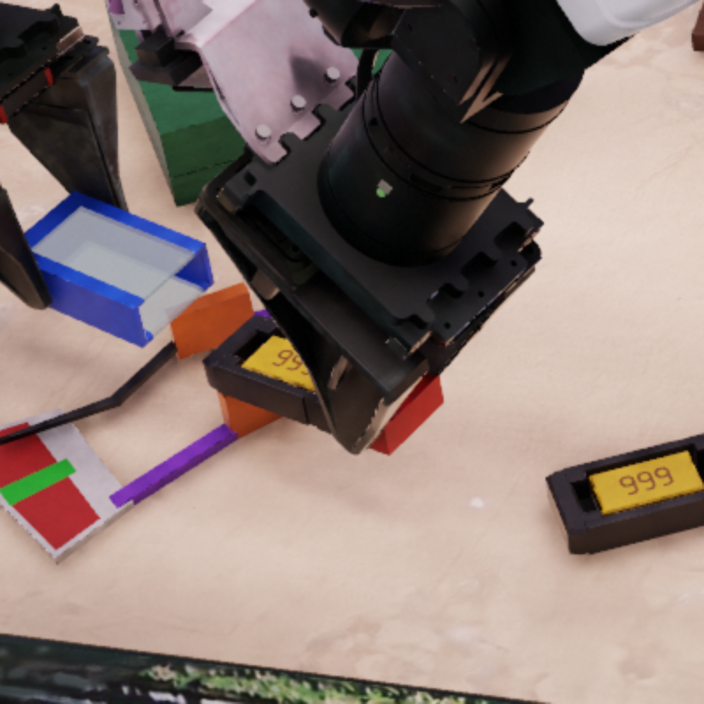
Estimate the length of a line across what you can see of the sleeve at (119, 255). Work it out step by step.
True size ≈ 5.1 cm
Edge pixels: (90, 325), (137, 216)
Apparent size = √((137 − 90)² + (325 − 216)²) = 119 px
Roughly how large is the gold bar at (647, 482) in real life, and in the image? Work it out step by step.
True size ≈ 4.1 cm
Edge pixels: (593, 496), (696, 471)
Apparent size = √((696 − 593)² + (496 − 471)²) = 106 px
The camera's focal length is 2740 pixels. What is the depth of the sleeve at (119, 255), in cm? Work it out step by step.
Depth = focal length × true size / apparent size = 2740 × 5.1 / 119 = 117.4 cm
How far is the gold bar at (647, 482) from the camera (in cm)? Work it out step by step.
Depth = focal length × true size / apparent size = 2740 × 4.1 / 106 = 106.0 cm
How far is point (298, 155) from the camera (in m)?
0.968
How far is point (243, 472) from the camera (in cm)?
110.9
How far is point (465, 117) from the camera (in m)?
0.851
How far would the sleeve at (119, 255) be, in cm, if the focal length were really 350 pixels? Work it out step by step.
Depth = focal length × true size / apparent size = 350 × 5.1 / 119 = 15.0 cm
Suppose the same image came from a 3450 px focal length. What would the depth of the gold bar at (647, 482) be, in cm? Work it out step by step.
Depth = focal length × true size / apparent size = 3450 × 4.1 / 106 = 133.4 cm
